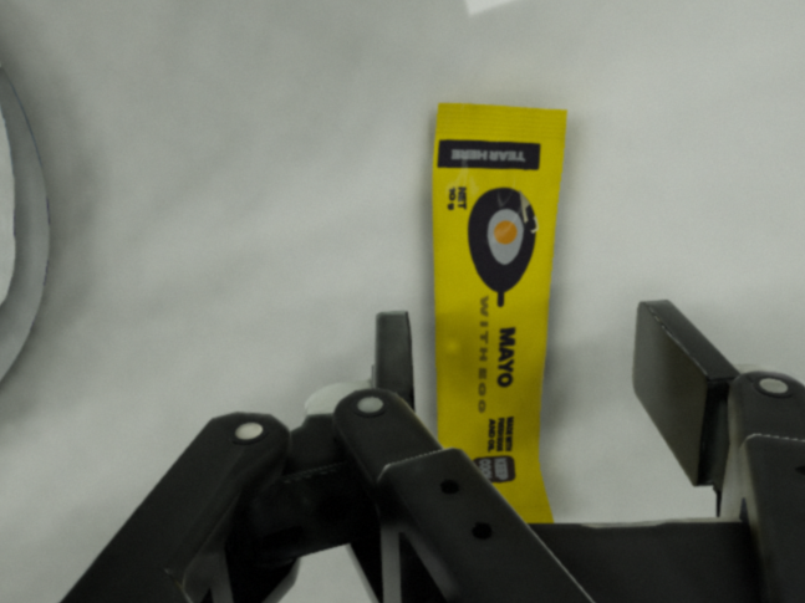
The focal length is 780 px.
In the picture from the camera on the wrist, what's the up/down difference between the yellow packet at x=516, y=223 and the gripper's direction line, in centimeters? Digits only. Use signs: + is up.
2.5
Is the gripper pointing at point x=446, y=419 tightly enough, meaning within 4 cm? Answer yes or no.
Yes
Please say if point x=26, y=214 is on the left or right of the tool.
left
How far ahead of the fingertips, along the gripper's axis, is the yellow packet, in centimeters? Digits only.
1.0
Robot, how far are your fingertips from point x=560, y=156, in centimeters? Digits only.
4.2
Say whether I should move up or down, in my camera's view, to point at point x=26, y=214.
up
